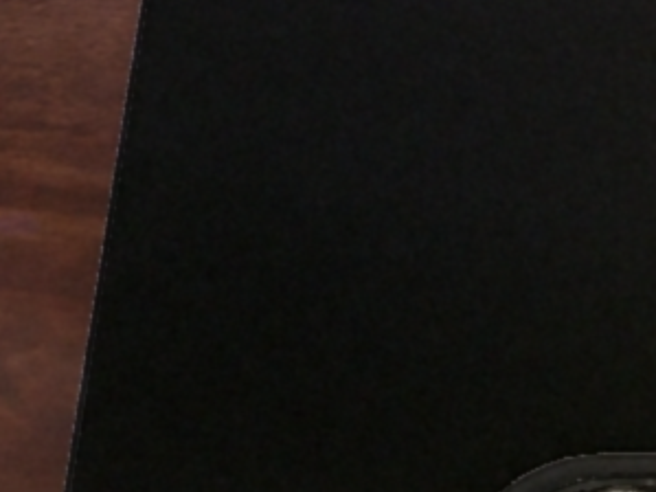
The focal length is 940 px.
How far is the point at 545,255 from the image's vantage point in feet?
0.307

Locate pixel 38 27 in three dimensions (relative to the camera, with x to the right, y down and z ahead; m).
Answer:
(-0.061, -0.047, 0.206)

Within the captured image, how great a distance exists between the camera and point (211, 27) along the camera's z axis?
110 millimetres

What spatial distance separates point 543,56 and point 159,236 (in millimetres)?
46

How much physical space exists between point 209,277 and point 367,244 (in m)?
0.016

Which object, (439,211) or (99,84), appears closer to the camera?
(439,211)

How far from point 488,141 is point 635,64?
0.019m

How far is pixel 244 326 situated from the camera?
0.313ft

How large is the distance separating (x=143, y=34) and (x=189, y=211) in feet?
0.078

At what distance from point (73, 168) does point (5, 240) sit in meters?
0.019

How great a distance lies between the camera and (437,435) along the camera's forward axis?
0.088 m

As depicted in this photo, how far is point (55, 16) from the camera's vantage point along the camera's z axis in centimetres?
20.6

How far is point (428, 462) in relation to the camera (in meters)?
0.088

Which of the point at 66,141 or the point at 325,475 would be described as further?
the point at 66,141

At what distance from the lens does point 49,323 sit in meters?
0.180

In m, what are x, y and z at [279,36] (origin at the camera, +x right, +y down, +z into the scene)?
(-0.005, -0.024, 0.108)

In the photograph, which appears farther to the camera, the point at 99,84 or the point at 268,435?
the point at 99,84

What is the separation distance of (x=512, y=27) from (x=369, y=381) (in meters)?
0.043

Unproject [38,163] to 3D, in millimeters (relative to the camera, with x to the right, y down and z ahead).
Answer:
(-57, -16, 193)

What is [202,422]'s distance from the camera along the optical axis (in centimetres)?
9.2

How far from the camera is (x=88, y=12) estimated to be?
8.06 inches
